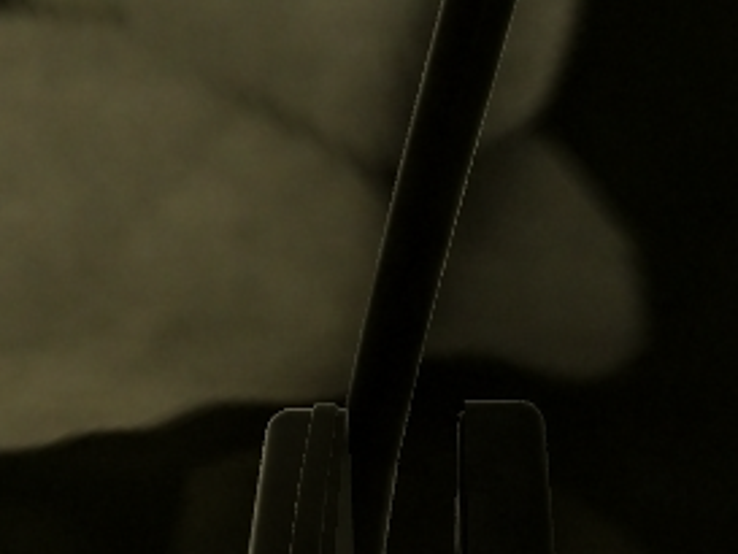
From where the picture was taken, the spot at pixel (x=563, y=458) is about 173 mm away.
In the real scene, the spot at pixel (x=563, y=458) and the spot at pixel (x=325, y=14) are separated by 50 mm, point to point.
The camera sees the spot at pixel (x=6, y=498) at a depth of 184 mm.
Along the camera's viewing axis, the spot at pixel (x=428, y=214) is 149 mm out.
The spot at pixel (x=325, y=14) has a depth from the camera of 147 mm.
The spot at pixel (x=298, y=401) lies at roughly 167 mm from the camera.
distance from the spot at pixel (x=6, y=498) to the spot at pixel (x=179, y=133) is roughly 50 mm
